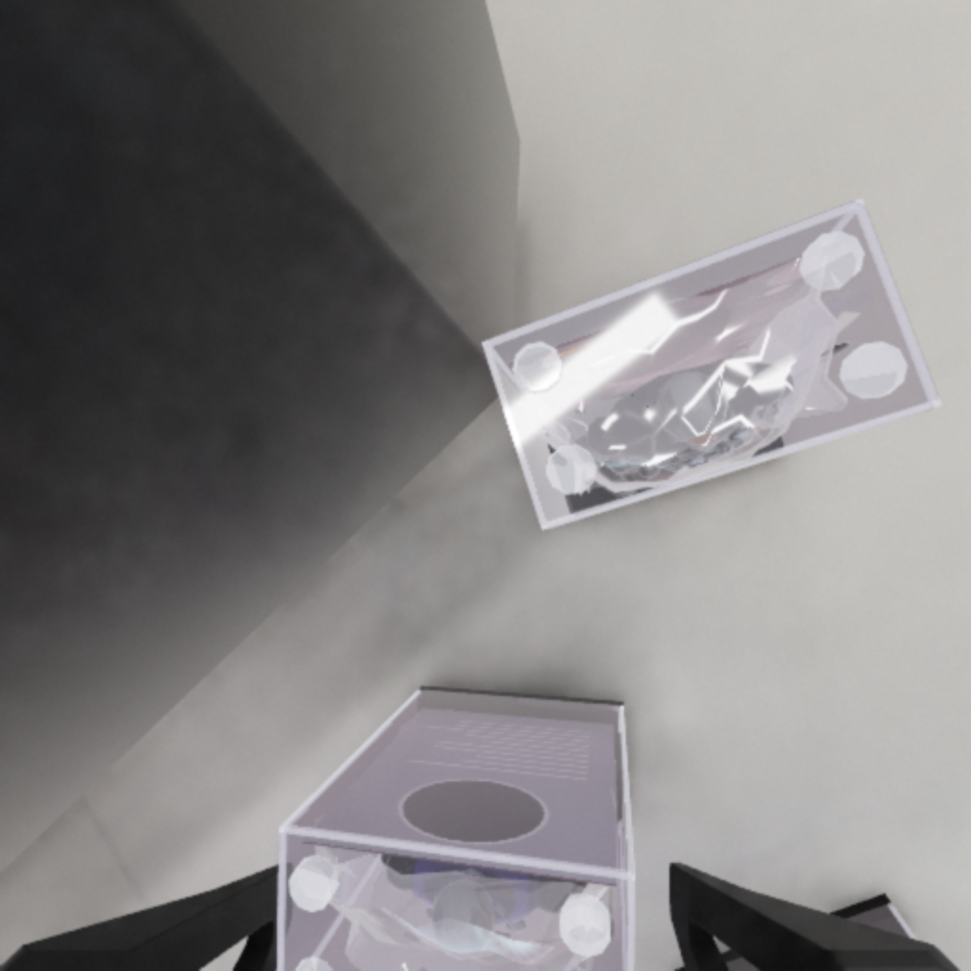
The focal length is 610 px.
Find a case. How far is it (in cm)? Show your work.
Pixel: (820, 363)
Endpoints: (510, 432), (902, 301)
Size in the image = √((902 - 510)² + (432 - 301)²) = 413 px
Physical size ≈ 8.5 cm
Depth = focal length × physical size / size in the image = 610 × 8.5 / 413 = 12.6 cm
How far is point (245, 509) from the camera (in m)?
0.136
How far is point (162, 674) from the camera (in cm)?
19.0
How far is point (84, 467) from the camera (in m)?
0.085
